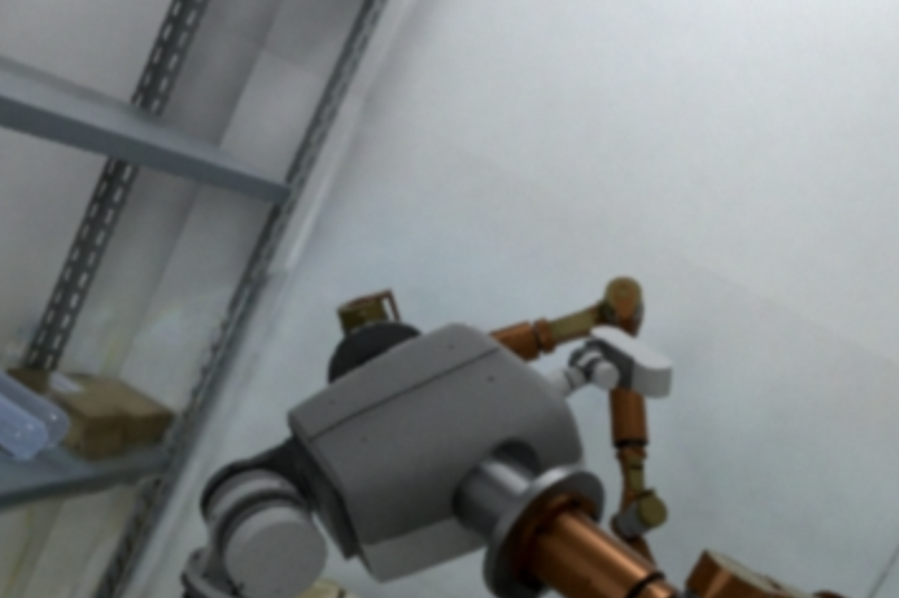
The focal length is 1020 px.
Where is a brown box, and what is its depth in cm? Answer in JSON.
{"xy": [107, 415], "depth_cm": 198.0}
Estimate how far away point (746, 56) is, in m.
1.86
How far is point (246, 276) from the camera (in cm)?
208.9
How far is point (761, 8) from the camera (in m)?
1.85
